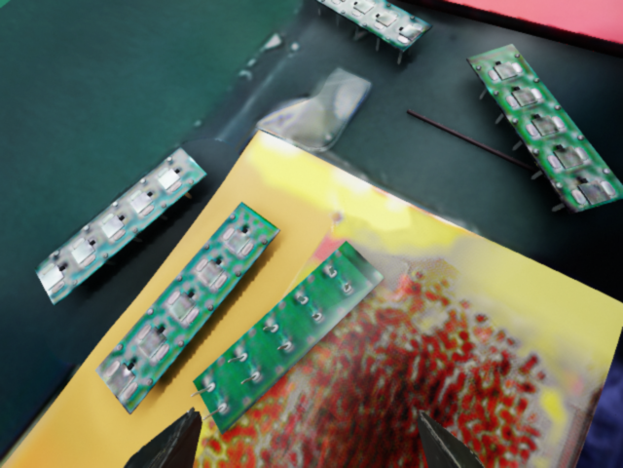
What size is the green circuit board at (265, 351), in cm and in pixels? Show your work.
Physical size ≈ 15.4 cm
Edges: (207, 408), (363, 257)
Size in the image = √((363 - 207)² + (408 - 257)²) = 217 px
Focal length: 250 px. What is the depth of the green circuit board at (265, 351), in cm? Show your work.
Depth = focal length × physical size / size in the image = 250 × 15.4 / 217 = 17.7 cm
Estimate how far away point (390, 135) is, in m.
0.234
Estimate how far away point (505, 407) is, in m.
0.158
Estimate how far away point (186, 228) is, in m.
0.229
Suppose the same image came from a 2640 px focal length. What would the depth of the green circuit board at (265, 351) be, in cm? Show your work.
Depth = focal length × physical size / size in the image = 2640 × 15.4 / 217 = 187.4 cm
